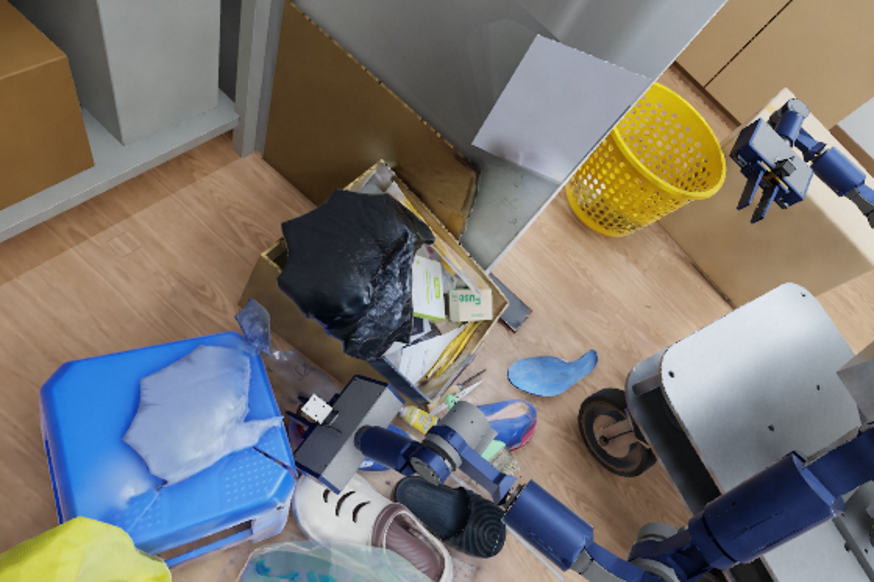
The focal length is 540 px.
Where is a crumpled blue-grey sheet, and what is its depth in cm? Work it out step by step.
Position in the image: (206, 422)
Edge pixels: (168, 366), (221, 460)
Apparent size = sqrt((221 - 168)^2 + (460 - 366)^2) = 108 px
Physical size ≈ 12.7 cm
Distance from the camera = focal length * physical size / apparent size = 540 * 12.7 / 108 = 63.5 cm
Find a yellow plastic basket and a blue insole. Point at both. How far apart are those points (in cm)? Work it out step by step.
Yellow plastic basket: at (631, 205), depth ≈ 130.7 cm
Blue insole: at (529, 372), depth ≈ 117.1 cm
Gap in the image plane ≈ 46.5 cm
Depth gap = 130.7 - 117.1 = 13.6 cm
Distance = sqrt(gap in the image plane^2 + depth gap^2) = sqrt(46.5^2 + 13.6^2) = 48.4 cm
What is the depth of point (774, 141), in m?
1.016
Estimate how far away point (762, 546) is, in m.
0.539
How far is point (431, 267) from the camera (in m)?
0.937
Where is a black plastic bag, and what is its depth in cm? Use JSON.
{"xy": [369, 281], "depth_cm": 70.4}
